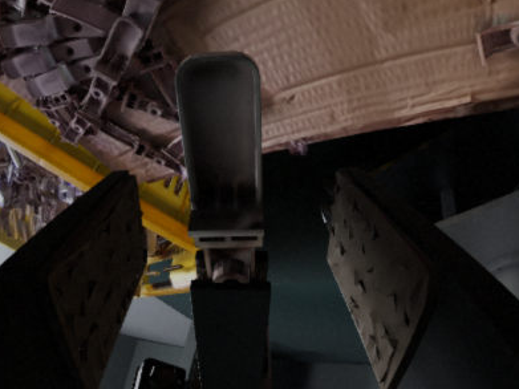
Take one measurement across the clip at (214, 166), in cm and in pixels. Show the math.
Actual size ~ 2.0 cm
Opposite edges: (186, 167), (261, 166)
Apparent size = sqrt((261 - 186)**2 + (167 - 166)**2) = 75 px
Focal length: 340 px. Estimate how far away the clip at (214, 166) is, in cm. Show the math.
Distance = focal length * actual size / apparent size = 340 * 2.0 / 75 = 9.1 cm
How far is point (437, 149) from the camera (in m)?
0.416
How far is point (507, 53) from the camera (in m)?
0.134
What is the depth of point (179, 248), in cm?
69.2
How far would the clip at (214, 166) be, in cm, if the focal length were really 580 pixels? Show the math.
Distance = focal length * actual size / apparent size = 580 * 2.0 / 75 = 15.5 cm
